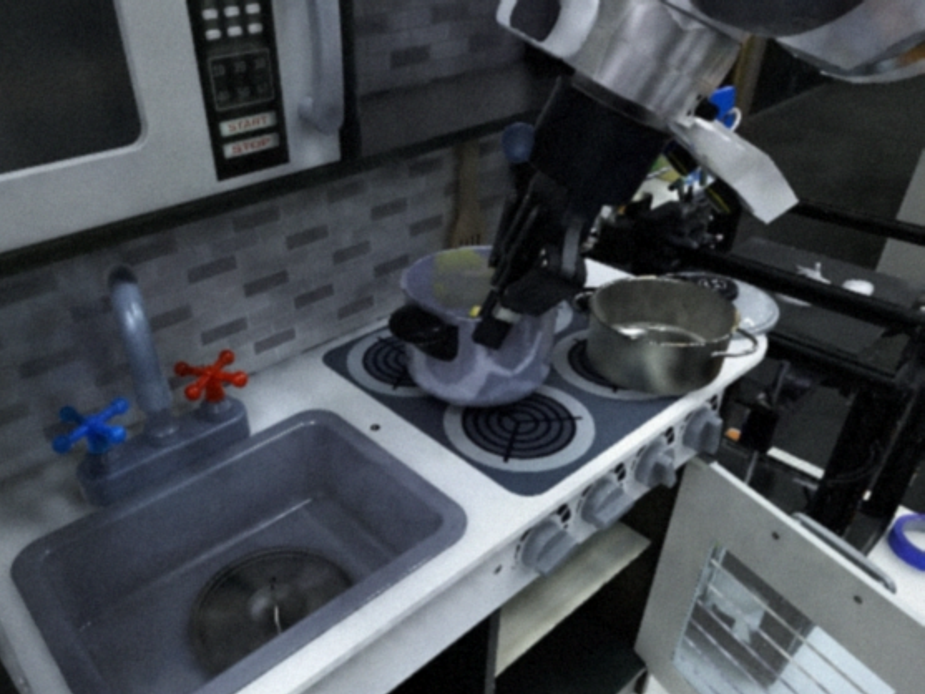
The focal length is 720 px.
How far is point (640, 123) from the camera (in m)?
0.40
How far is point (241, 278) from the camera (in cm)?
58.9
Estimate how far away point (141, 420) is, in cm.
58.7
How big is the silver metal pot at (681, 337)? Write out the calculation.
Actual span ~ 12.6 cm
Edge pixels: (588, 355), (738, 310)
Span in pixels = sqrt((738 - 588)**2 + (355 - 310)**2) = 157 px
